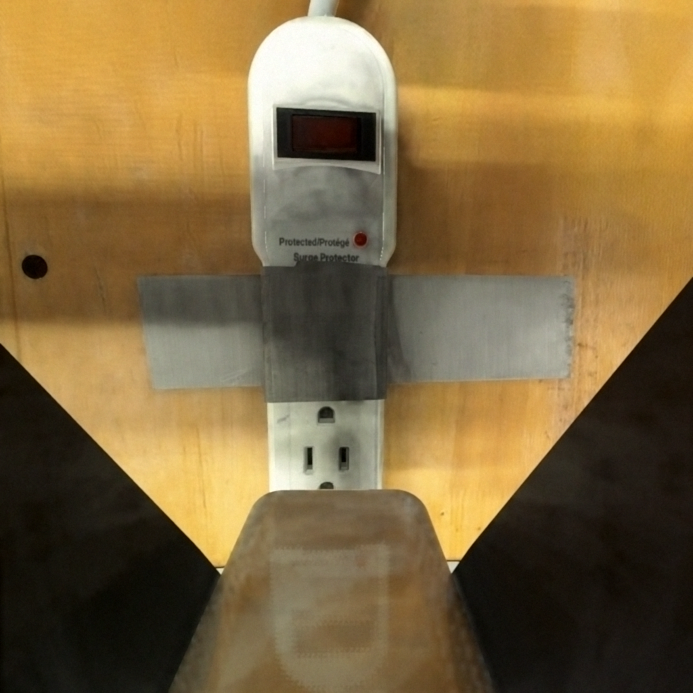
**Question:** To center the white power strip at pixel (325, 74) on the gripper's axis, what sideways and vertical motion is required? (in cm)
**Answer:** It's 0.3 centimetres left and 13.8 centimetres up in the gripper's frame.

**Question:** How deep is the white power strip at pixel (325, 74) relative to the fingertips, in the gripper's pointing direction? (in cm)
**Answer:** Roughly 2.0 centimetres.

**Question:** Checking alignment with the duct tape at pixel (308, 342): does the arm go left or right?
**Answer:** Easy: left.

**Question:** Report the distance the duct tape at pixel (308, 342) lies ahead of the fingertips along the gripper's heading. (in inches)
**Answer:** Looks like 1.7 inches.

